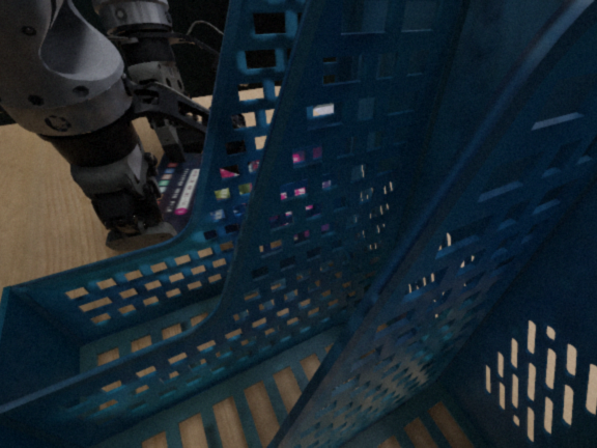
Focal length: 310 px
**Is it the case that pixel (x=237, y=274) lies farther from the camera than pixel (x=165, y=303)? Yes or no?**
No.

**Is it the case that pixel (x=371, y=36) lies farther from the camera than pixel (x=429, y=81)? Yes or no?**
No.

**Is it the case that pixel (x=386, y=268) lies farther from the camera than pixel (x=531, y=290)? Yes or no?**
No.

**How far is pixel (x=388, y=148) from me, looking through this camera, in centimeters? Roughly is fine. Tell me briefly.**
That's 16 cm.

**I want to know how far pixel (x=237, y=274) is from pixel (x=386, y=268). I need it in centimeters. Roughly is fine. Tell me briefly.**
About 12 cm.

